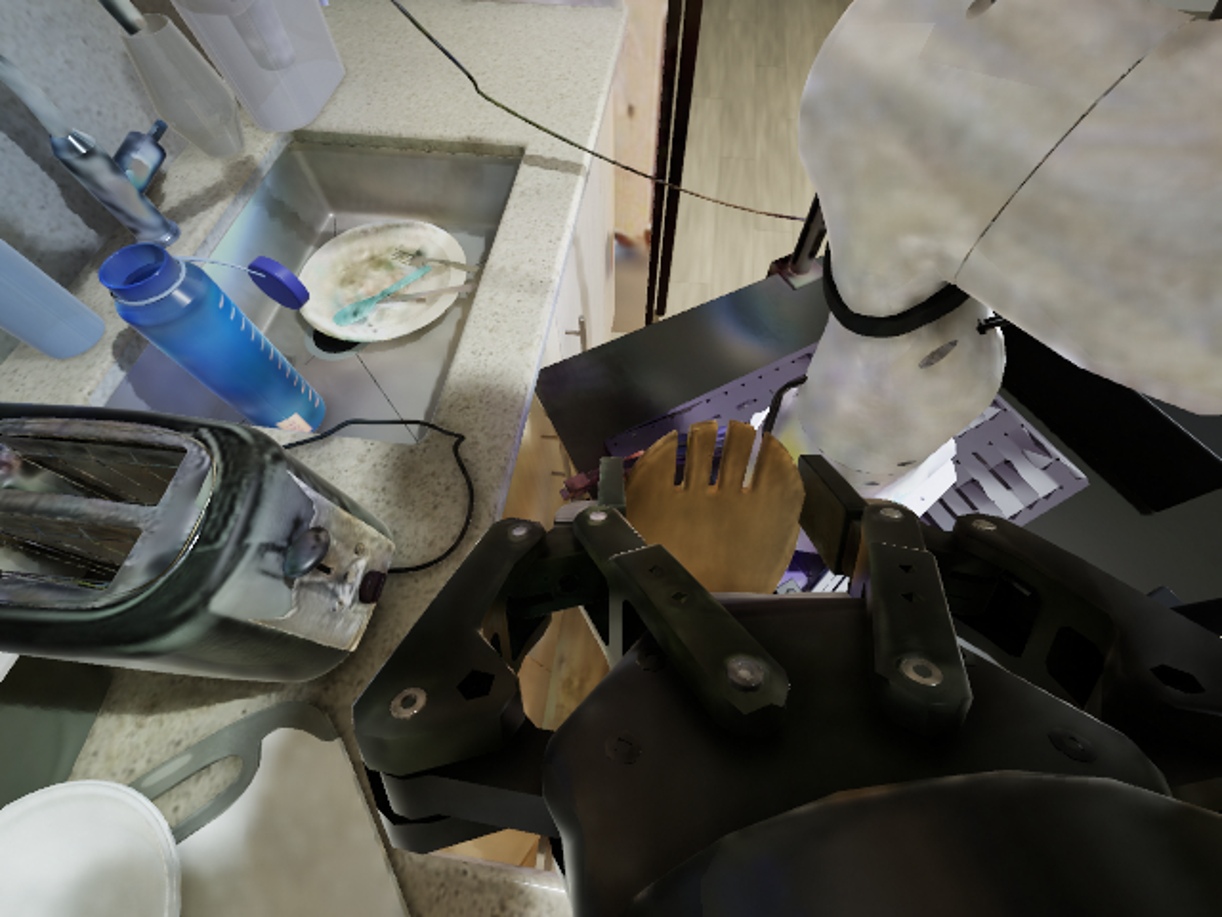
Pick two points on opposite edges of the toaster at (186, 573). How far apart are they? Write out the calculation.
Actual span: about 15.1 cm
Endpoints: (175, 674), (203, 418)
Span in the image = sqrt((203 - 175)^2 + (674 - 418)^2) = 258 px
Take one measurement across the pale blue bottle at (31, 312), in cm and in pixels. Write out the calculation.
Actual span: about 7.0 cm
Endpoints: (13, 336), (55, 282)
Span in the image = sqrt((55 - 13)^2 + (336 - 282)^2) = 68 px
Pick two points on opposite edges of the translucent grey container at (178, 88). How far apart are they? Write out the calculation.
Actual span: about 9.6 cm
Endpoints: (154, 110), (208, 63)
Span in the image = sqrt((208 - 154)^2 + (110 - 63)^2) = 72 px
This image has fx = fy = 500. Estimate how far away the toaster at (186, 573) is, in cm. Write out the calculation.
Depth = focal length * actual span / span in the image = 500 * 15.1 / 258 = 29.3 cm
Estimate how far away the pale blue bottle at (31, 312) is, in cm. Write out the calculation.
Depth = focal length * actual span / span in the image = 500 * 7.0 / 68 = 51.5 cm
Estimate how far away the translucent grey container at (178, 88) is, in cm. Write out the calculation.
Depth = focal length * actual span / span in the image = 500 * 9.6 / 72 = 66.7 cm
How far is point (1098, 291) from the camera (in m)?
0.190
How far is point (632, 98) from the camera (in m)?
1.094
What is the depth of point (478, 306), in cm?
61.1
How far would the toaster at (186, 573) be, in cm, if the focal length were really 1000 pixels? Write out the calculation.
Depth = focal length * actual span / span in the image = 1000 * 15.1 / 258 = 58.5 cm
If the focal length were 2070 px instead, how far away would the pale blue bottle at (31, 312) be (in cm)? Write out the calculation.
Depth = focal length * actual span / span in the image = 2070 * 7.0 / 68 = 213.1 cm
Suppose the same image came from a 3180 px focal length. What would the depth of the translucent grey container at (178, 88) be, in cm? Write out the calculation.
Depth = focal length * actual span / span in the image = 3180 * 9.6 / 72 = 424.0 cm
